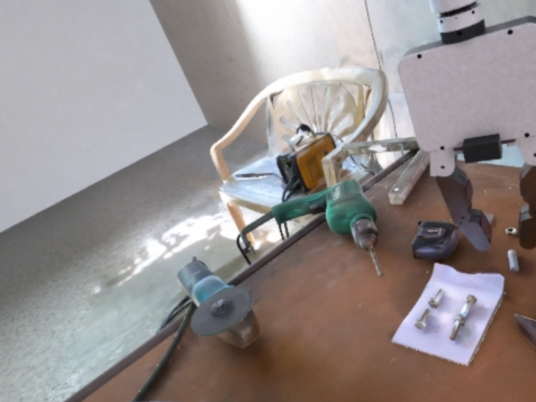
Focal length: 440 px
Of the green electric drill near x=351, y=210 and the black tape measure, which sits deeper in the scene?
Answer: green electric drill
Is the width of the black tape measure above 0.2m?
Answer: No.
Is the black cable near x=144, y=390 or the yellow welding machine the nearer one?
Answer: black cable
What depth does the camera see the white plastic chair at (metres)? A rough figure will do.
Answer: 2.16
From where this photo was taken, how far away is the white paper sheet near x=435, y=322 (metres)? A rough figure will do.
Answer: 0.57
